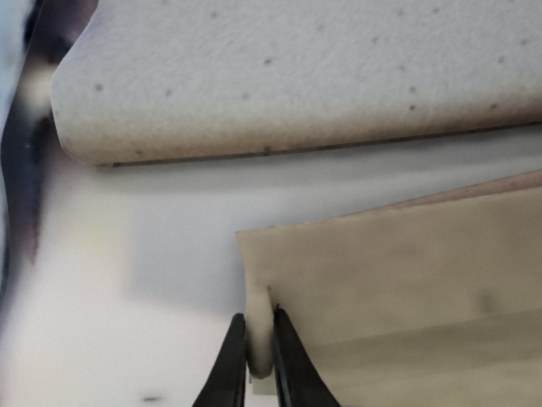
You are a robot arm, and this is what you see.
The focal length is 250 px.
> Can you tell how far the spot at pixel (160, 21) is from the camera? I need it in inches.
I'd say 4 in.
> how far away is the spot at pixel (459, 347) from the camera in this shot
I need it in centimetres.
Maybe 10 cm.
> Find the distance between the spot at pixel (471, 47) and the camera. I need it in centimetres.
The camera is 10 cm from the spot at pixel (471, 47).
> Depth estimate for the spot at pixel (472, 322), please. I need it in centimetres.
I'd estimate 10 cm.
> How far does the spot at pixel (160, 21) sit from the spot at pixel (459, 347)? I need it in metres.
About 0.18 m.
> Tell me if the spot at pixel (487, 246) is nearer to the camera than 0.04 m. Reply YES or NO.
NO
